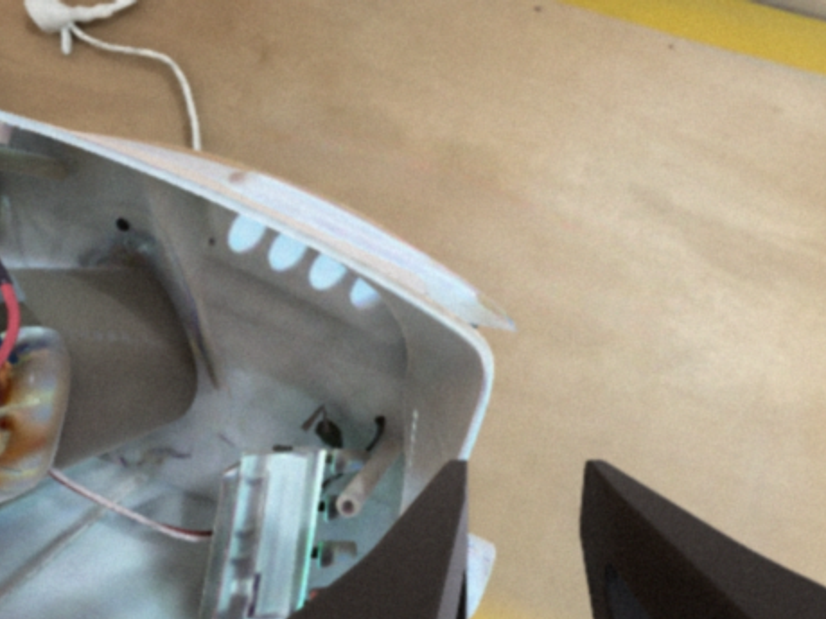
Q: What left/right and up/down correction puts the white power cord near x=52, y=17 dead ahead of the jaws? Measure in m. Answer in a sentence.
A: Move 0.263 m to the left and 0.123 m up to align with the white power cord near x=52, y=17.
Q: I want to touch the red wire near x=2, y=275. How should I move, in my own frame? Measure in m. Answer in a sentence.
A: Shift 0.117 m to the left, 0.024 m up and 0.047 m forward.
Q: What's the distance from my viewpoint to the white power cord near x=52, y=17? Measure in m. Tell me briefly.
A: 0.298 m or so.
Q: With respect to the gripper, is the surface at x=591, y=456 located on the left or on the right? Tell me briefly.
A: Confirmed: right.
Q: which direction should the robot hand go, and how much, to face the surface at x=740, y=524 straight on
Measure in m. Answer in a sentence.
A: 0.118 m to the right and 0.118 m down should do it.
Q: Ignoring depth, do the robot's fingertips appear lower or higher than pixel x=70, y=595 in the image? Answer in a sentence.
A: In the image, the robot's fingertips appear higher than pixel x=70, y=595.
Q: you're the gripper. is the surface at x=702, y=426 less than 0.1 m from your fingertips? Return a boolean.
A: False
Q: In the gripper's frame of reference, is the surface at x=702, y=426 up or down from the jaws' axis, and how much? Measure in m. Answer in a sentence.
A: For the arm to point straight at the surface at x=702, y=426, its up/down shift in the end effector's frame is 0.081 m down.
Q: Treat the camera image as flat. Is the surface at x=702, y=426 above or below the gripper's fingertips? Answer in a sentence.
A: The surface at x=702, y=426 appears above the gripper's fingertips in the camera image.
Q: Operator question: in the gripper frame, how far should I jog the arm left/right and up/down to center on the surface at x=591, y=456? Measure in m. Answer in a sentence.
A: To line the gripper up with the surface at x=591, y=456 in its own frame, it should move 0.049 m to the right and 0.092 m down.
